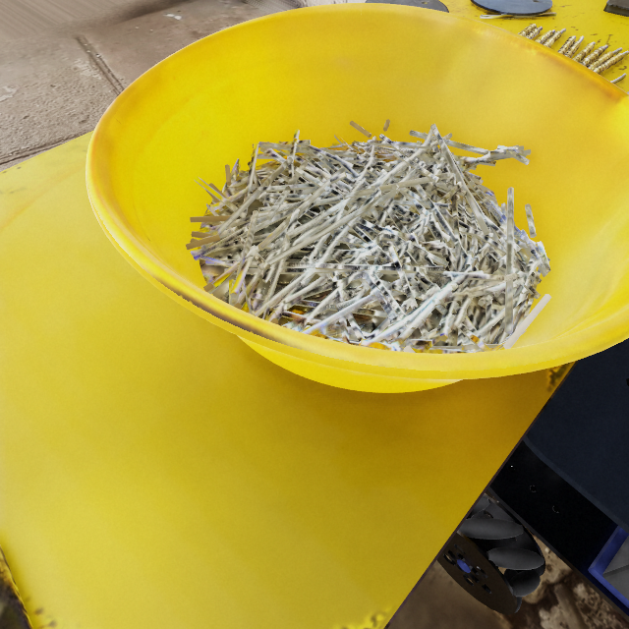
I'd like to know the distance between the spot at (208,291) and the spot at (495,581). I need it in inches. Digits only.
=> 20.0
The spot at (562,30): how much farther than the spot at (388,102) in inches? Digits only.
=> 6.0
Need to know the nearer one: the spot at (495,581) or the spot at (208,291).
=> spot at (208,291)
